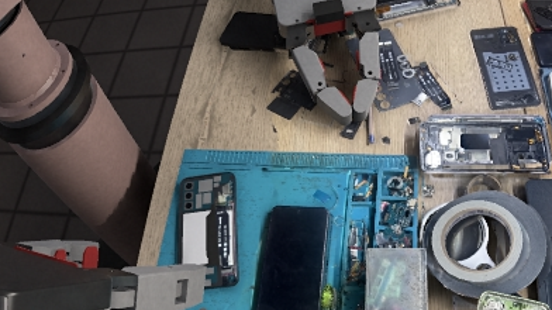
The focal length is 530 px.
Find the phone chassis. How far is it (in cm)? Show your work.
Pixel: (521, 134)
Edge pixels: (419, 147), (546, 147)
Size in the image = 546 - 419 = 127 px
Physical size ≈ 16.6 cm
Distance from the camera = focal length · physical size / size in the image = 530 · 16.6 / 127 = 69.3 cm
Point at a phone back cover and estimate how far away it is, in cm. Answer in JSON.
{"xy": [499, 90], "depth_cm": 74.1}
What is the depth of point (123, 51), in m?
1.96
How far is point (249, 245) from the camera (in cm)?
62.9
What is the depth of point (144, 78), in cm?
186.1
